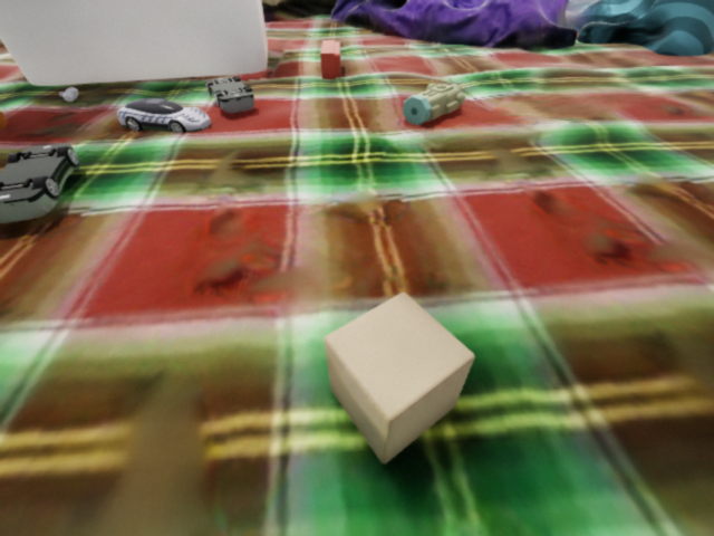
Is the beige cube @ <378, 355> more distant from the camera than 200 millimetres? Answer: no
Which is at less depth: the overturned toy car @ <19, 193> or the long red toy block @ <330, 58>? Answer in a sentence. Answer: The overturned toy car is closest.
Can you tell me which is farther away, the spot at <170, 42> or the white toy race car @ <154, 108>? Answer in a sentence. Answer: I think the spot at <170, 42>.
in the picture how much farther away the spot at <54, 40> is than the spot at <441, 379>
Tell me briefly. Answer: 231 millimetres behind.
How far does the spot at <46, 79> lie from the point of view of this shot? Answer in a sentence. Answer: Its depth is about 323 millimetres.
